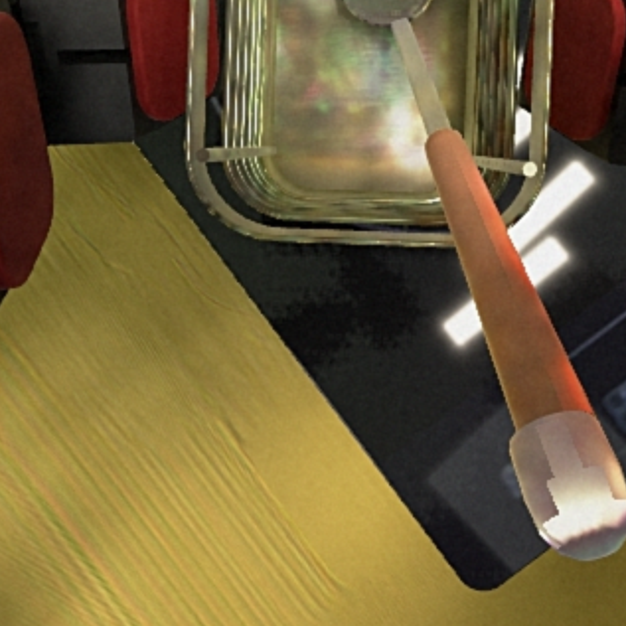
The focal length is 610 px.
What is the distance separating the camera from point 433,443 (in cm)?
27.7

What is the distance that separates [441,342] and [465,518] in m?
0.075

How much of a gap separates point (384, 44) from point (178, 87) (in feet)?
0.310

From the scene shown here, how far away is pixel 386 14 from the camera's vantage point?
0.183 meters

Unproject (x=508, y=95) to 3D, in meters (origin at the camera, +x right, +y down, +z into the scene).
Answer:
(0.051, -0.056, 0.144)

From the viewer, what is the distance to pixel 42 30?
114 mm

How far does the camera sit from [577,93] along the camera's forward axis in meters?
0.120

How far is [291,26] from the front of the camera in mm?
199

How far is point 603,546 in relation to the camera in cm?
8.4

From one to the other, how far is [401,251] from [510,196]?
0.168 ft

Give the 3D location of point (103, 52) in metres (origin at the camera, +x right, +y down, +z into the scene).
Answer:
(-0.044, -0.056, 0.126)

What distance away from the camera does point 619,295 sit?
0.253 meters

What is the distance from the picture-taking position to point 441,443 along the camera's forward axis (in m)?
0.277

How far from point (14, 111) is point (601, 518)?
0.093 meters
